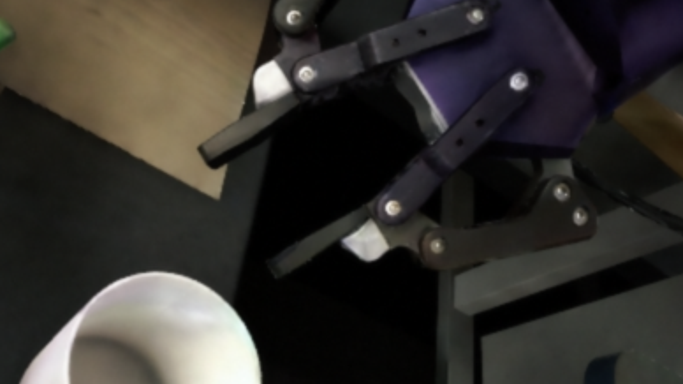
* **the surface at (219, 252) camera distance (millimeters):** 349
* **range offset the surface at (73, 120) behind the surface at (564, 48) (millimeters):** 109
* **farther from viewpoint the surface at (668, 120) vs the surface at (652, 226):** surface at (652, 226)
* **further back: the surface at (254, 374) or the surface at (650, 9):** surface at (254, 374)
